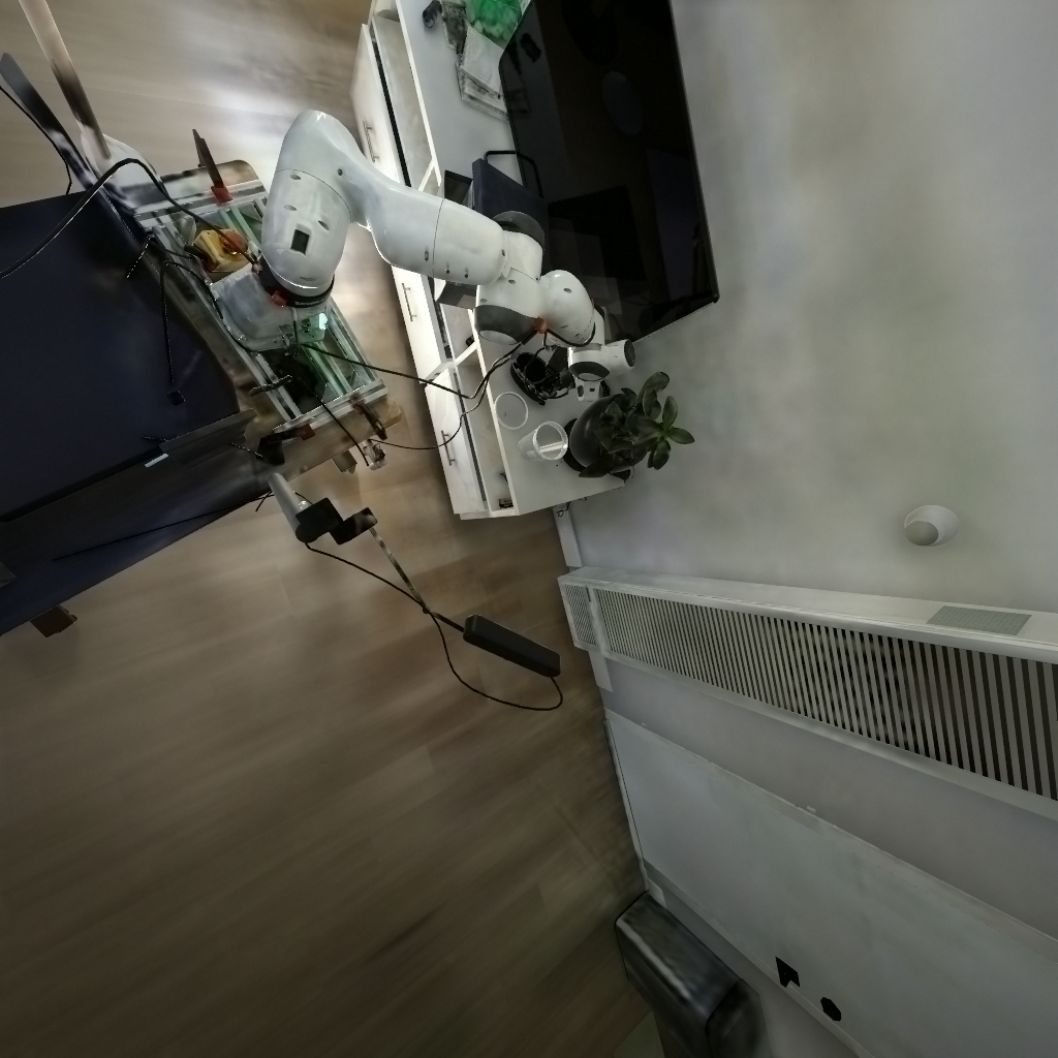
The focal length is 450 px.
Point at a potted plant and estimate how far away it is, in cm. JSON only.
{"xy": [626, 430], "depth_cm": 137.9}
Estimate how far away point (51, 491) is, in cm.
77.9
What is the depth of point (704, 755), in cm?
183.0
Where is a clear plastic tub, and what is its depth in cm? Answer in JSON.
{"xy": [552, 437], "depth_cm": 141.7}
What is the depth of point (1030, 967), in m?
1.068
